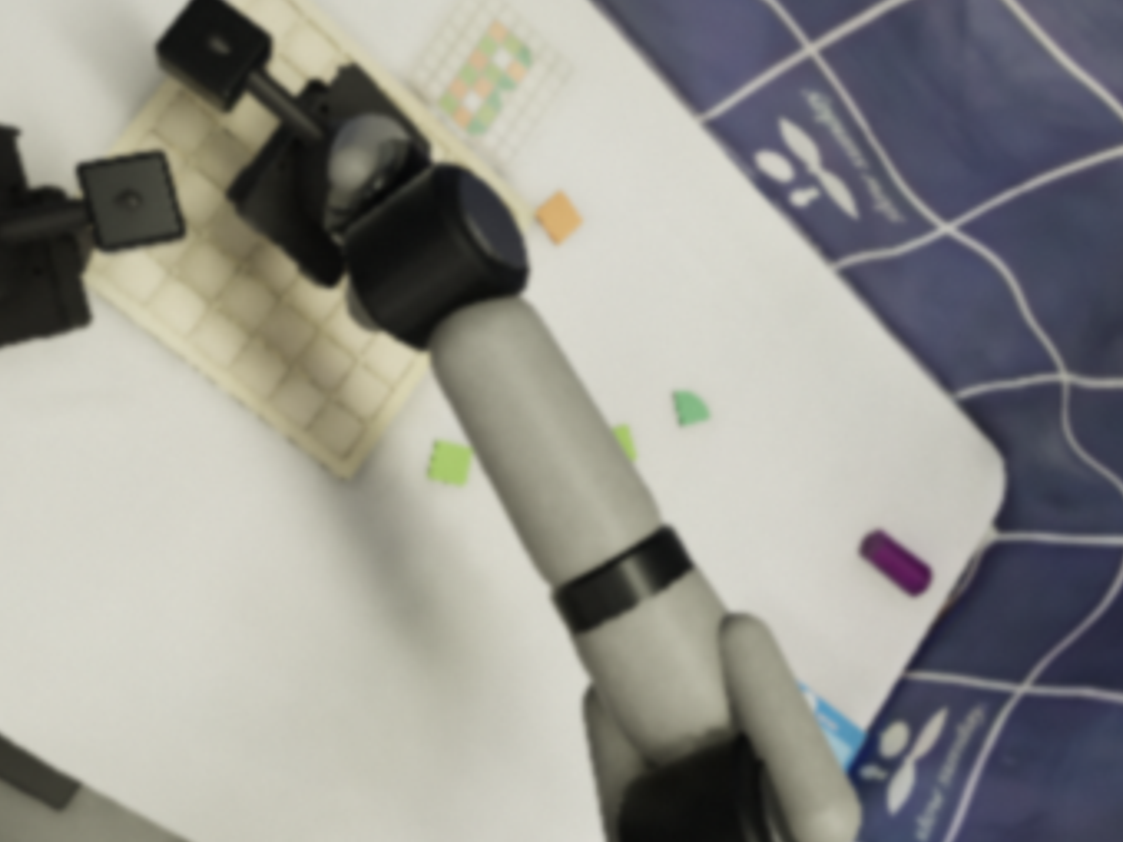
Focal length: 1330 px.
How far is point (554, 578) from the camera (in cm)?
57.6
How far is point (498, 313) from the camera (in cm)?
56.0
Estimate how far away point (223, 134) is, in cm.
78.7
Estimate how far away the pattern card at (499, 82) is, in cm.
82.0
